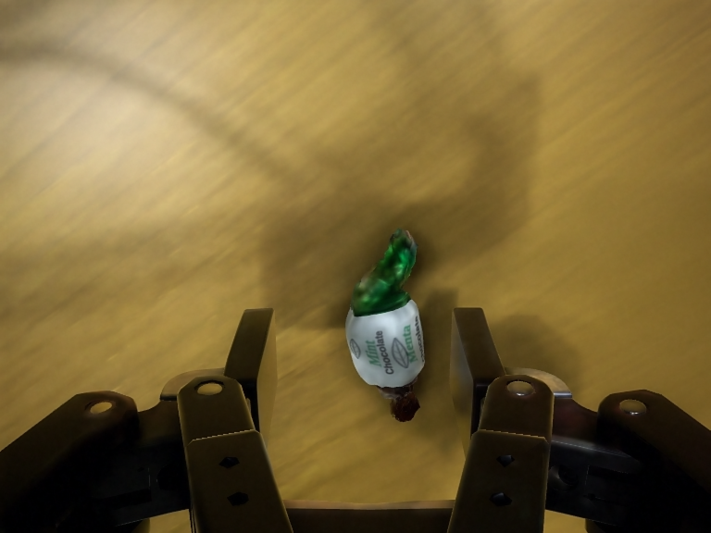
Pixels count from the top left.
nearer of pixel <326, 473> and the wrapped candy near <388, 345>:
wrapped candy near <388, 345>
farther from lens, pixel <35, 33> or pixel <234, 489>:
pixel <35, 33>
camera range to pixel <393, 238> (m):
0.20
